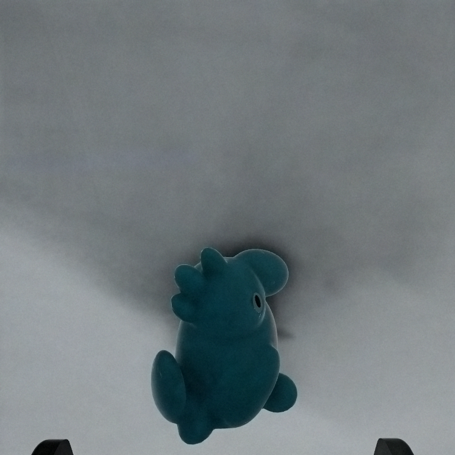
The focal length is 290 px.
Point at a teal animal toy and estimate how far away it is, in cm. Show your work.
Location: (246, 365)
Endpoints: (213, 248), (227, 428)
Size in pixels = √((227 − 213)² + (428 − 248)²) = 181 px
True size ≈ 7.3 cm
Depth = focal length × true size / size in pixels = 290 × 7.3 / 181 = 11.7 cm
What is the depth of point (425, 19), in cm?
10.7
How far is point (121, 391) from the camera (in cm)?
16.7
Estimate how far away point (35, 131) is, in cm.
11.7
